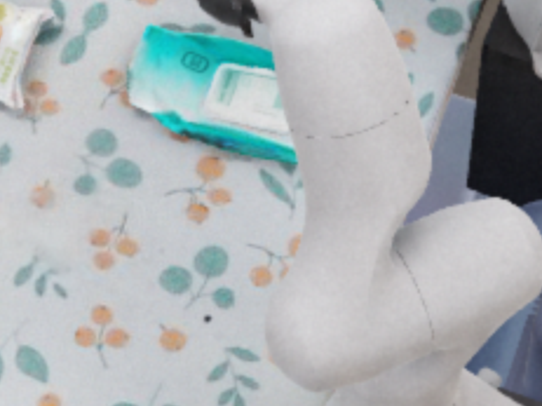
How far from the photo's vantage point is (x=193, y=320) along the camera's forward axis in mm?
4305

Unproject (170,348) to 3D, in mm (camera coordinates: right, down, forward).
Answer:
(-96, 138, 4292)

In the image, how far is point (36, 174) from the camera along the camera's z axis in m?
4.367

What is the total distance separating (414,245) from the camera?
389.8 cm

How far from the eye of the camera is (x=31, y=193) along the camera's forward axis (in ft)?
14.301

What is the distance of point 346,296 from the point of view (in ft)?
12.659

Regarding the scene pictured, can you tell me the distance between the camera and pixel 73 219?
4.348 meters

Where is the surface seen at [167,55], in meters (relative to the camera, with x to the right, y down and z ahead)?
(-0.100, -0.144, 4.398)

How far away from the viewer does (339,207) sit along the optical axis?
383.4 cm

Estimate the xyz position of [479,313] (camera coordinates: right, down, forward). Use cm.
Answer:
(17.9, 9.5, 390.5)

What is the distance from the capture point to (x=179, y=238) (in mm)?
4341

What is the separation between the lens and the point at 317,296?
3866mm
